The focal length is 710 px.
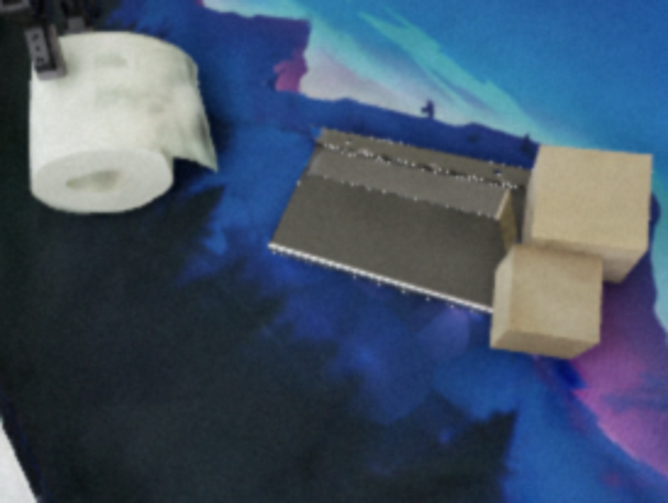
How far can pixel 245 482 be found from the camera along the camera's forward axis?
18.63 inches

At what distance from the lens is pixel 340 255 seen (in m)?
0.51

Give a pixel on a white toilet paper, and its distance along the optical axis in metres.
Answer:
(108, 111), 0.521 metres

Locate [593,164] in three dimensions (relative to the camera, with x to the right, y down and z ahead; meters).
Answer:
(0.147, -0.049, 0.417)

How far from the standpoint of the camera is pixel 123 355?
1.765 feet

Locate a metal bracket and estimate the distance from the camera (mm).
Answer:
(418,206), 506 mm

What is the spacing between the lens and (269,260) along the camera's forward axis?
0.53 meters

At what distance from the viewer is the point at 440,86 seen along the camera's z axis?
54.0 cm

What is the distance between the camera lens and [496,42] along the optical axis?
1.771 feet

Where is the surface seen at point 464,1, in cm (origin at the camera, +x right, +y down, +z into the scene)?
(9.9, -19.2, 56.2)

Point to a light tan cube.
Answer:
(566, 318)

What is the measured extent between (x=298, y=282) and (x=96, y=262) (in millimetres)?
182

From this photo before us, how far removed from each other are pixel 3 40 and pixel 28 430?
410 millimetres

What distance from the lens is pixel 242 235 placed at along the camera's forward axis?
54.5 centimetres

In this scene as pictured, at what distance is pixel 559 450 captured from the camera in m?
0.42

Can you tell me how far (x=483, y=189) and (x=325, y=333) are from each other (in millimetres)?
155
